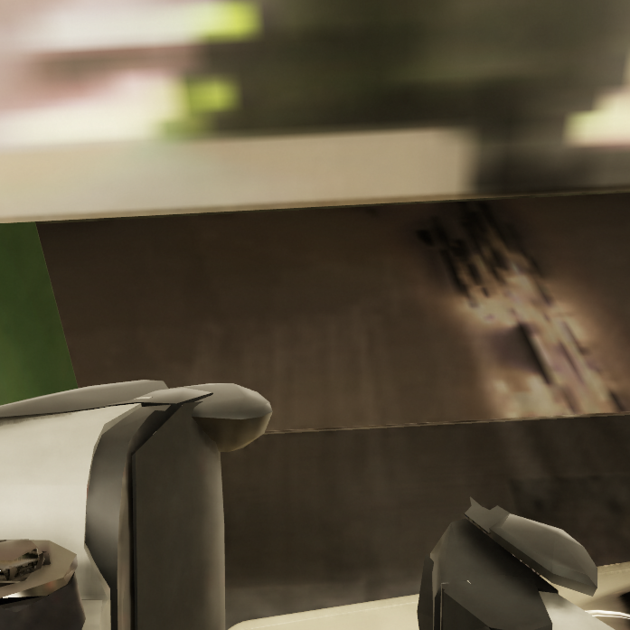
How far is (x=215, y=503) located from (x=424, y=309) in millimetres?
368

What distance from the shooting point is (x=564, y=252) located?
49.1 centimetres

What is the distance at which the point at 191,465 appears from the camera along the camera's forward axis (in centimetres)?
7.2

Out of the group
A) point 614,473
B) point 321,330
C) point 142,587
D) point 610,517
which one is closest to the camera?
point 142,587

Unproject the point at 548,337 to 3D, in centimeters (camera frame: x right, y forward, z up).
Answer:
(12.6, 40.6, -1.2)

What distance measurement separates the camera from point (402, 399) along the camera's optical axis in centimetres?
36.6

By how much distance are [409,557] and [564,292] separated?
8.82 inches

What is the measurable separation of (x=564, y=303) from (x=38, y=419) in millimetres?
407

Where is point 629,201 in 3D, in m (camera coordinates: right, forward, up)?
(0.234, 0.557, 0.085)

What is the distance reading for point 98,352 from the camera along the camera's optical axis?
0.416 meters

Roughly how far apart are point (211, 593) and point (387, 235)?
0.461m

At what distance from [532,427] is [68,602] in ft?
1.046

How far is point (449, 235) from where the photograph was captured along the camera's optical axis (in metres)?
0.522

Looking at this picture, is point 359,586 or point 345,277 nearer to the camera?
point 359,586

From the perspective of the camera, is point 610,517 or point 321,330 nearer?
point 610,517

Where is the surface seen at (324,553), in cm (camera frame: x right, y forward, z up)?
(0.3, 28.7, -9.1)

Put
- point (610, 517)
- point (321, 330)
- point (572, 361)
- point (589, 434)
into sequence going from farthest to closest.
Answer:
point (321, 330)
point (572, 361)
point (589, 434)
point (610, 517)

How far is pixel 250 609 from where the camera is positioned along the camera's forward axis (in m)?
0.267

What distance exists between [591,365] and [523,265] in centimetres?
11.3

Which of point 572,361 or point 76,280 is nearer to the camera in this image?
point 572,361

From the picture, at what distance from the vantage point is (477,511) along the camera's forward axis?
94 mm

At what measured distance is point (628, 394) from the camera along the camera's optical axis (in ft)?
1.182

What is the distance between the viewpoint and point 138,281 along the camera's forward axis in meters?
0.486
